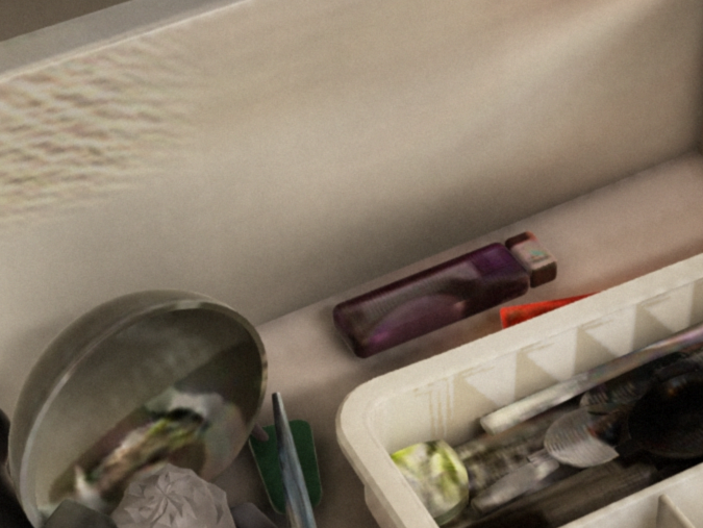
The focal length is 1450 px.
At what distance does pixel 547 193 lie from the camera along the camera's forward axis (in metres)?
0.53

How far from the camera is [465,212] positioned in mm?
512

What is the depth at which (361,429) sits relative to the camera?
1.291 ft

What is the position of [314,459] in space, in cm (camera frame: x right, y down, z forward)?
(-1.1, 6.0, 44.4)

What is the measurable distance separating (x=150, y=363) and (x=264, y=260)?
62 mm

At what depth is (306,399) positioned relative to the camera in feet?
1.54

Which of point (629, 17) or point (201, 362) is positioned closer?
point (201, 362)

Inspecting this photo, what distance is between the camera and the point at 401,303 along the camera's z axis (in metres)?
0.48

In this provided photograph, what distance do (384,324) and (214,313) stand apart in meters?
0.07

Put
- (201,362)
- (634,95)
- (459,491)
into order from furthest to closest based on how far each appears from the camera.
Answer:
(634,95) > (201,362) > (459,491)

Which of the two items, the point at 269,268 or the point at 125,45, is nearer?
the point at 125,45

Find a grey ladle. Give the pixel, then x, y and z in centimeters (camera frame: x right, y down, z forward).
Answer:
(159, 409), at (-5.8, 4.4, 44.4)

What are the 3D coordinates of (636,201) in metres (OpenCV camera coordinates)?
(0.104, -0.023, 0.531)

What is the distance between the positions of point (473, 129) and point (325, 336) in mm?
86

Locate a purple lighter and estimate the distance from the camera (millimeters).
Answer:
(398, 316), 479 millimeters

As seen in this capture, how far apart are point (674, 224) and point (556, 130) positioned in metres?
0.06

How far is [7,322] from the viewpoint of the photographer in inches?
17.56

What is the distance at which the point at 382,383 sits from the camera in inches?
15.99

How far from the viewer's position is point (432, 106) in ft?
1.56
